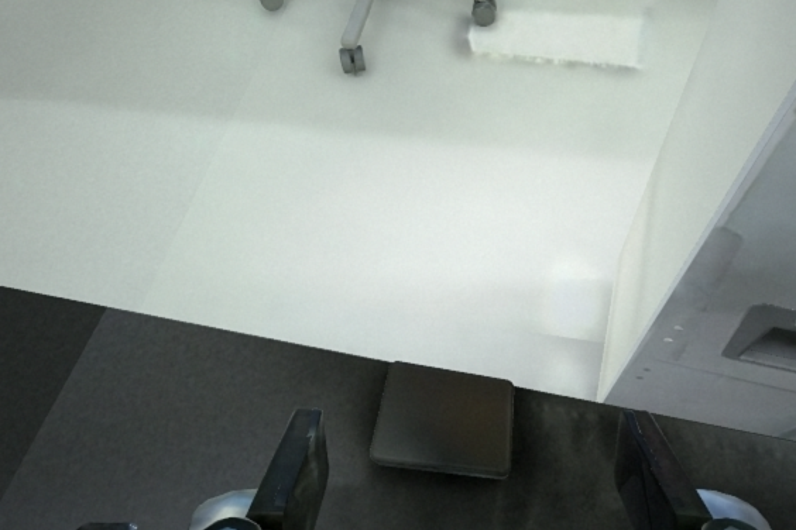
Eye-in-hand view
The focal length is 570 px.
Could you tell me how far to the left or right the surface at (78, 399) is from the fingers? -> Left 6.0 inches.
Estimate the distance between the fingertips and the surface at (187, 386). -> About 5.1 inches.
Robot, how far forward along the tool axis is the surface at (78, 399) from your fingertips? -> About 2.5 inches.
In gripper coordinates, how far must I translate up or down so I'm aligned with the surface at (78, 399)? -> Down 1.3 inches.
